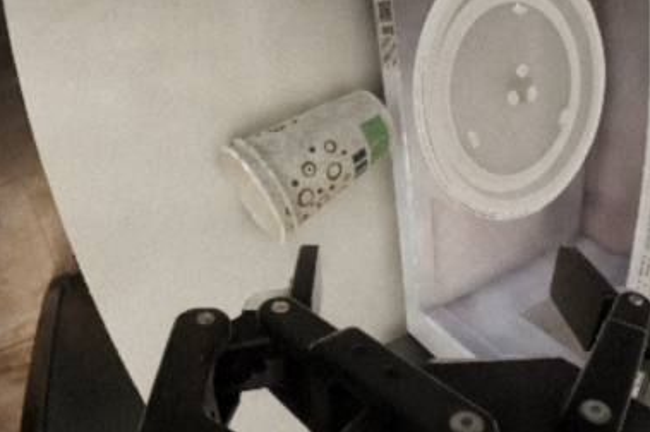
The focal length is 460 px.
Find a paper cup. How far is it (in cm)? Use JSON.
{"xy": [251, 192], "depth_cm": 39.1}
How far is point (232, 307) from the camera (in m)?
0.425
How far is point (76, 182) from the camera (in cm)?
31.8
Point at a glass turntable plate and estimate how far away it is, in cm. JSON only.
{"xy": [527, 55], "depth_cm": 39.4}
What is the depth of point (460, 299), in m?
0.492
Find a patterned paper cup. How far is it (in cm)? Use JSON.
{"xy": [302, 167], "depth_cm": 32.5}
